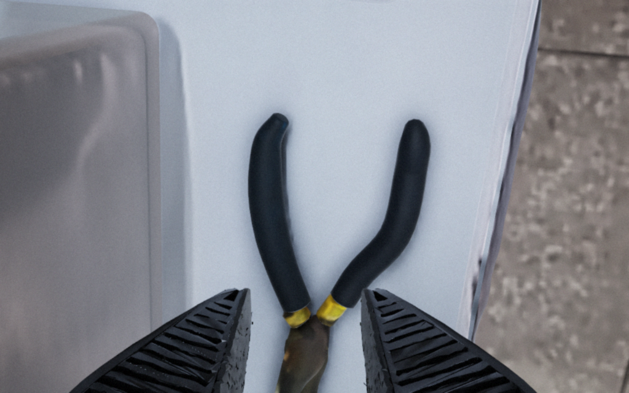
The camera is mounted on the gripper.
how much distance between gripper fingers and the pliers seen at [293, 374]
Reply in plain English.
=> Measured at the fingertips, my distance to the pliers is 89 mm.
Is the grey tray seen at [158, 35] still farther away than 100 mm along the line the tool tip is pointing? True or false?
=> false
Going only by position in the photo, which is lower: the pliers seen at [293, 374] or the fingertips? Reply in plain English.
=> The pliers seen at [293, 374] is lower in the photo.
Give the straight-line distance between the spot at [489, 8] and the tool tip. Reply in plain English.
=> From the end effector fingertips to the spot at [489, 8] it is 105 mm.
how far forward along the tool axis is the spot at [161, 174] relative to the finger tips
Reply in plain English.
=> For the fingertips to be even with the spot at [161, 174], the arm must advance 80 mm.
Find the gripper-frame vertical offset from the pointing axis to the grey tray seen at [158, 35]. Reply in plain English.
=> For the arm to point straight at the grey tray seen at [158, 35], its up/down shift in the gripper frame is 36 mm up.
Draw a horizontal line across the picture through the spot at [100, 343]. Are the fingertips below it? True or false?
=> False.
